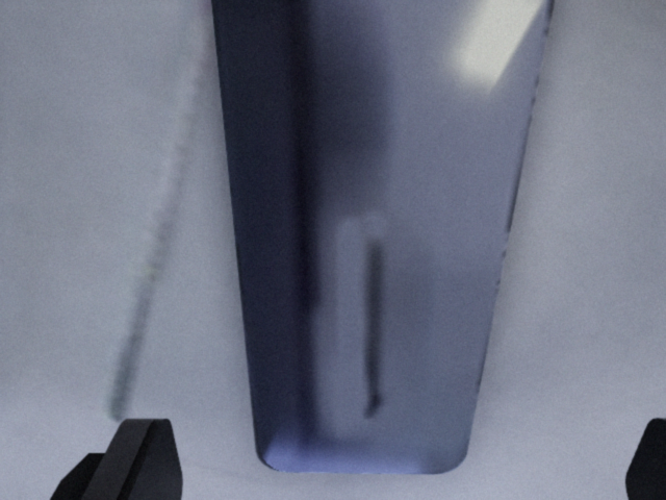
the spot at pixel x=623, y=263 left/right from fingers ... Right 8.0 cm
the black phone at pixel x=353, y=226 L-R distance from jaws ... Left 0.8 cm
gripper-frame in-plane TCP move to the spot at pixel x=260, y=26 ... Left 3.0 cm, up 6.9 cm
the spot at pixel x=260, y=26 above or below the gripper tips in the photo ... Above
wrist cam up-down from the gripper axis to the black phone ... Up 2.0 cm
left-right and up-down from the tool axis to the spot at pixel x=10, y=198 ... Left 11.1 cm, up 2.2 cm
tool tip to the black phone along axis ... 5.0 cm
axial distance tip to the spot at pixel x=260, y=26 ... 5.0 cm
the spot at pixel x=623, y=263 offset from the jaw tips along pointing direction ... 6.6 cm
